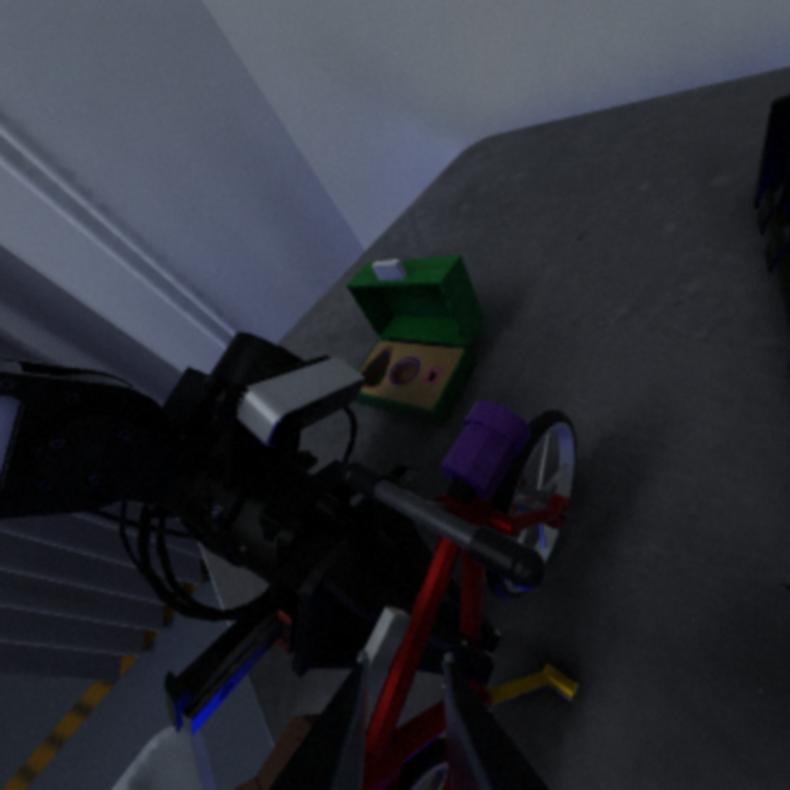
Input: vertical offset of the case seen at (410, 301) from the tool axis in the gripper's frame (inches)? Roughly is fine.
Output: The gripper should go 6 inches up.
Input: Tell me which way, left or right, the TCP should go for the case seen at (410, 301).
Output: The answer is right.
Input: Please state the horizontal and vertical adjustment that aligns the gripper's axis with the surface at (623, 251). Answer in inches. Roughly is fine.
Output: The gripper should go 8 inches right and 8 inches up.
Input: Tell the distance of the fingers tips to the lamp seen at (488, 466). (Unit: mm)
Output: roughly 65 millimeters
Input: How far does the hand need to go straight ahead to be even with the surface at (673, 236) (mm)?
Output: 236 millimeters forward.
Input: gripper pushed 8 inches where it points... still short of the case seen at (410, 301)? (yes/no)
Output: Yes.
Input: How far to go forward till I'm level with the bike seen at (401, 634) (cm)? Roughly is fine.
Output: Close to 2 centimeters.
